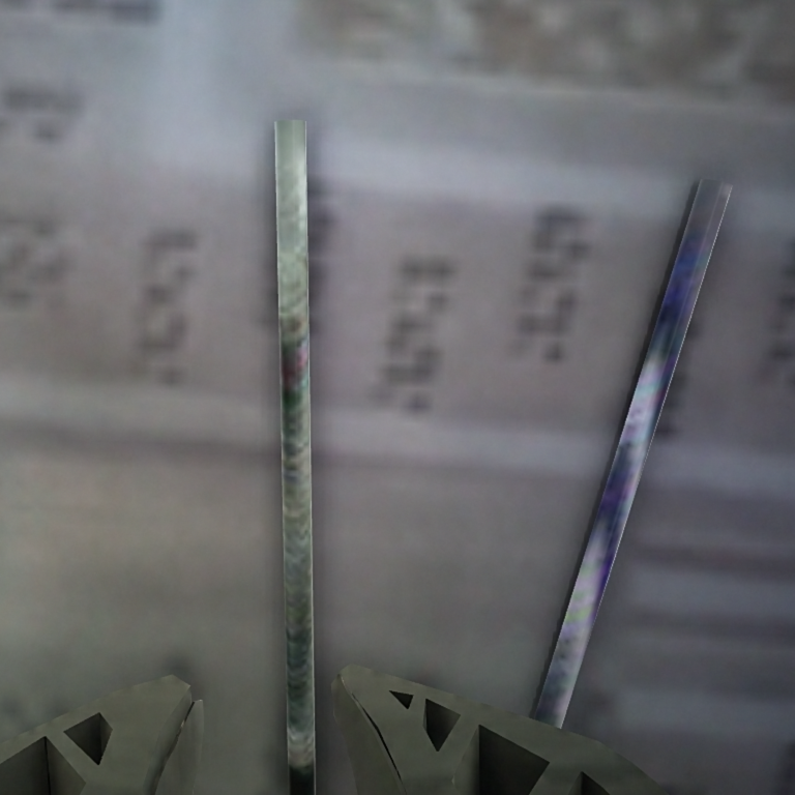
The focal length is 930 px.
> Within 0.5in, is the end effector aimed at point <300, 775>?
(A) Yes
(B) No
(B)
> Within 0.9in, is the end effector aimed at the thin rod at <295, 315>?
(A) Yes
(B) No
(B)
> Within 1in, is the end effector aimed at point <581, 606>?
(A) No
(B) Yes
(A)
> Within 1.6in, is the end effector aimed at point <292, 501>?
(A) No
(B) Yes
(B)
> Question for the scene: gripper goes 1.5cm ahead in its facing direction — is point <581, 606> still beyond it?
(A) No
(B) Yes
(B)
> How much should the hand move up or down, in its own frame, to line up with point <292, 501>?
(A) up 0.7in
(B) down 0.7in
(A)
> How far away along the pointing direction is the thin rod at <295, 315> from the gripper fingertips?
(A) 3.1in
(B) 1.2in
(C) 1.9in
(B)
